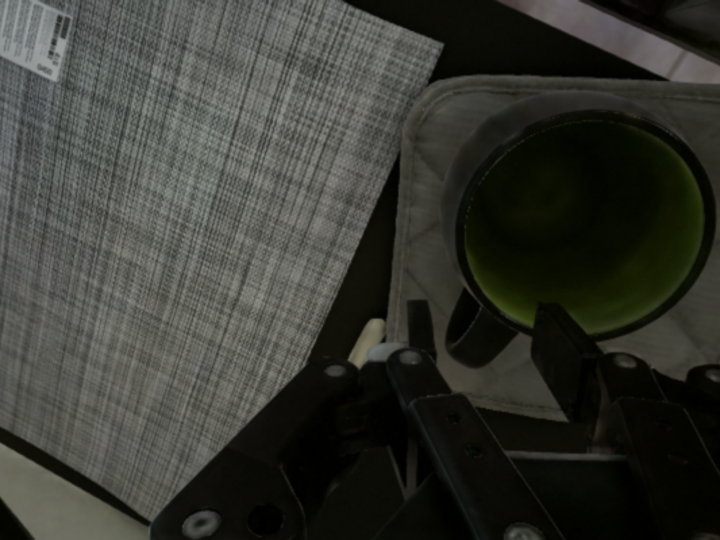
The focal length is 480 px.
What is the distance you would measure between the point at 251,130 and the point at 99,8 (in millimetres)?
124

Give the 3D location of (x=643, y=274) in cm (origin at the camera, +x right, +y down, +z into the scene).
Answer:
(12.8, 0.2, 21.7)

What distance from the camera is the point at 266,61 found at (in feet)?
0.97

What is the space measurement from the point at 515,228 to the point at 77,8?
1.018 ft

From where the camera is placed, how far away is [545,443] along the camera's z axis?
1.094 feet

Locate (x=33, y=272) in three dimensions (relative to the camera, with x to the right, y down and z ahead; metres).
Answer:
(-0.262, 0.002, 0.387)

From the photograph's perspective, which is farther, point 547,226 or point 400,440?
point 547,226

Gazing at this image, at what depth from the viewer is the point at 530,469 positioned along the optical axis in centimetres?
8.8

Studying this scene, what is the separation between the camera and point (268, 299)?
1.137 feet

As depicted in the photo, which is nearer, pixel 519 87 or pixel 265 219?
pixel 519 87

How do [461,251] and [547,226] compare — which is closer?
[461,251]

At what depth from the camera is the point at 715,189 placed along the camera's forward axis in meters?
0.26

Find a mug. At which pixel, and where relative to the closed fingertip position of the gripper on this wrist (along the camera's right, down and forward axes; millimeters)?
(616, 266), offset (88, -21, 76)

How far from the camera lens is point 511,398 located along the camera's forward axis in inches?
12.57

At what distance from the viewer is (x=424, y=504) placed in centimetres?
8.0

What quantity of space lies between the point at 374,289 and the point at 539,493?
0.811 ft

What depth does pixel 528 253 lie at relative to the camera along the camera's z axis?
10.99 inches

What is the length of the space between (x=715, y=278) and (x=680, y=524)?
0.26 m
